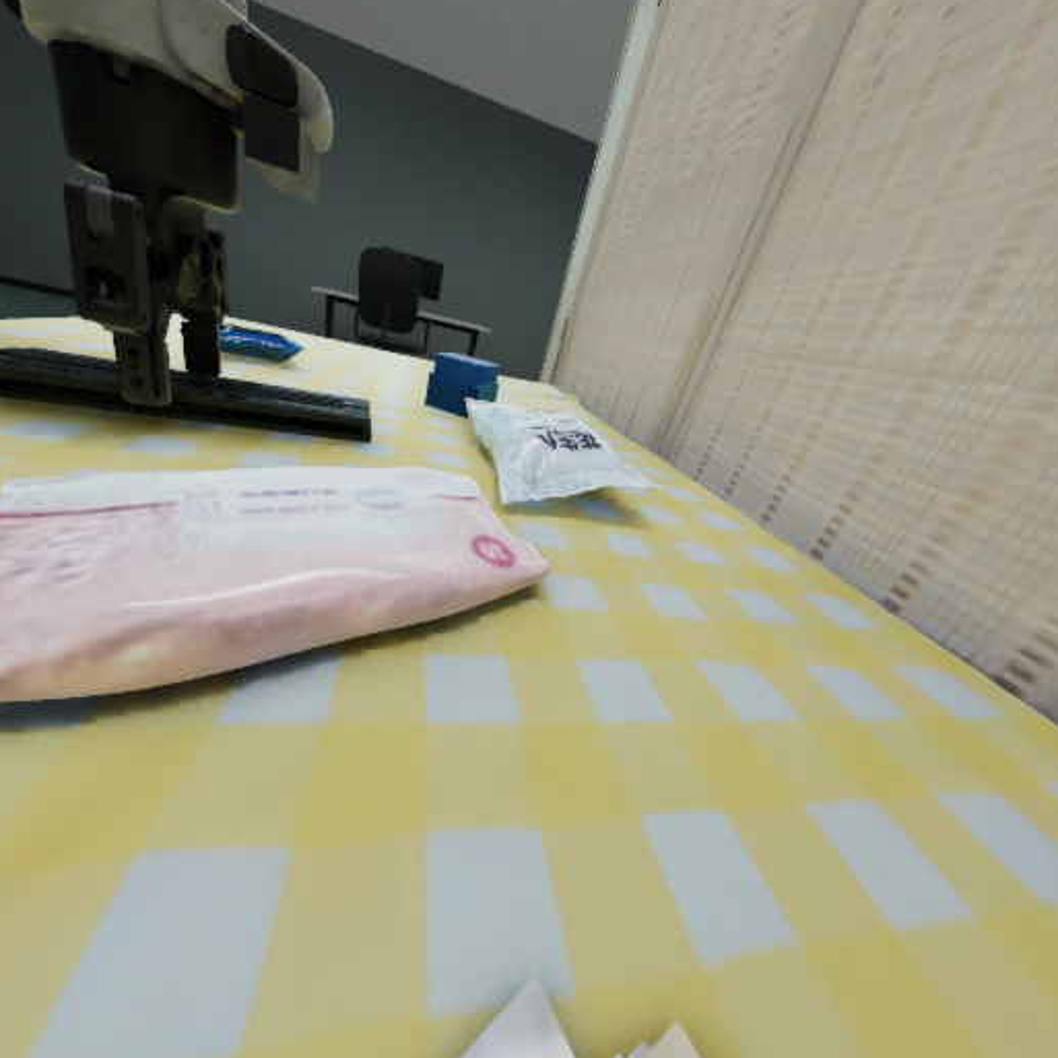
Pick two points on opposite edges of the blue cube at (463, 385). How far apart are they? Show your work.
Physical size: about 8.1 cm
Opposite edges: (429, 376), (496, 395)
Size in the image = sqrt((496 - 429)^2 + (395 - 376)^2) = 70 px
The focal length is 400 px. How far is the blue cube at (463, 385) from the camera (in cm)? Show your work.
Depth = focal length * physical size / size in the image = 400 * 8.1 / 70 = 46.3 cm
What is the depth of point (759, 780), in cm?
12.2
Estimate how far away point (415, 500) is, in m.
0.179
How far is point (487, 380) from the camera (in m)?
0.454
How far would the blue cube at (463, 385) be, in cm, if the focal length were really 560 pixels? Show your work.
Depth = focal length * physical size / size in the image = 560 * 8.1 / 70 = 64.8 cm
